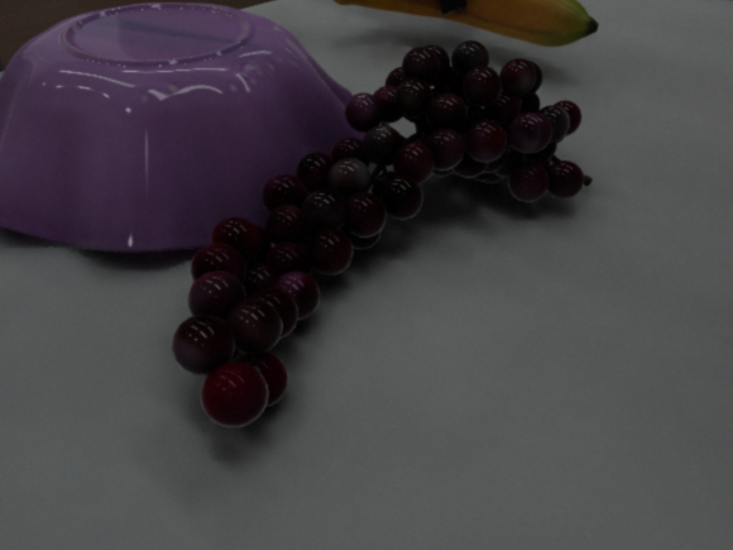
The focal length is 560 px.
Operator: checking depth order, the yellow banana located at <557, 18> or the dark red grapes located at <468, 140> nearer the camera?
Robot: Out of the yellow banana located at <557, 18> and the dark red grapes located at <468, 140>, closest to the camera is the dark red grapes.
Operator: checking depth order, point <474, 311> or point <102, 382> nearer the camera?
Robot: Out of point <474, 311> and point <102, 382>, closest to the camera is point <102, 382>.
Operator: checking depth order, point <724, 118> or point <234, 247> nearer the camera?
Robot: Out of point <724, 118> and point <234, 247>, closest to the camera is point <234, 247>.
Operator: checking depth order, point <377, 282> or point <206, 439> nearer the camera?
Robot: Out of point <377, 282> and point <206, 439>, closest to the camera is point <206, 439>.
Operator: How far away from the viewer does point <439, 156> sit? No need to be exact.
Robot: The camera sees point <439, 156> at a depth of 0.25 m.
